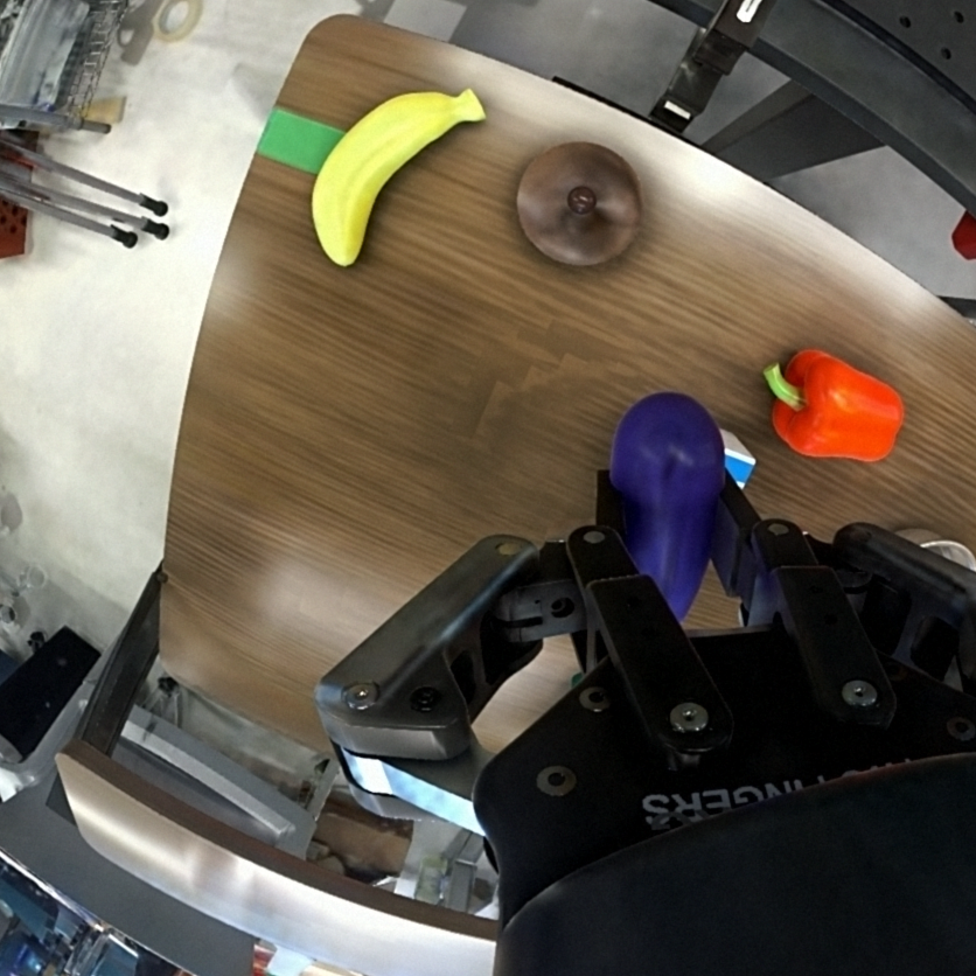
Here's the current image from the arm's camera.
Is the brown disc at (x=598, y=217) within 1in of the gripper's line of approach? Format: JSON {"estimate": false}
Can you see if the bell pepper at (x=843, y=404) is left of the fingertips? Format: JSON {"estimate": false}
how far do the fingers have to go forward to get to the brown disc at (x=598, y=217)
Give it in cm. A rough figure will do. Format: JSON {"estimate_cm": 9}
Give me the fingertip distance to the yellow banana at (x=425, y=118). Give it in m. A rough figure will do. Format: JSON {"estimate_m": 0.18}
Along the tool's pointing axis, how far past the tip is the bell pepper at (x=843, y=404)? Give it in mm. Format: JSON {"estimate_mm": 68}
